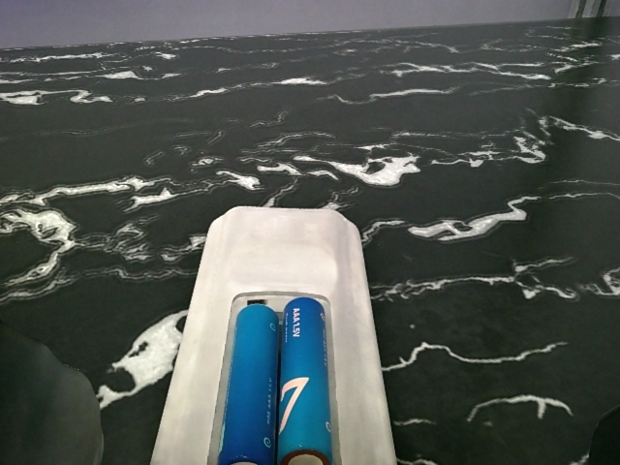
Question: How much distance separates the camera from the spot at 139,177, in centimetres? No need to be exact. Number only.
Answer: 24

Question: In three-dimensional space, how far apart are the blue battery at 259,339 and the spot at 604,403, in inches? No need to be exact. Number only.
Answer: 4

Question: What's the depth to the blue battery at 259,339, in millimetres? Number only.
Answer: 126

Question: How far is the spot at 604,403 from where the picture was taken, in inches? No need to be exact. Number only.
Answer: 6

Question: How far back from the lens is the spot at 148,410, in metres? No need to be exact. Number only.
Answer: 0.14

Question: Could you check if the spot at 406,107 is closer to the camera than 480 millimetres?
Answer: Yes

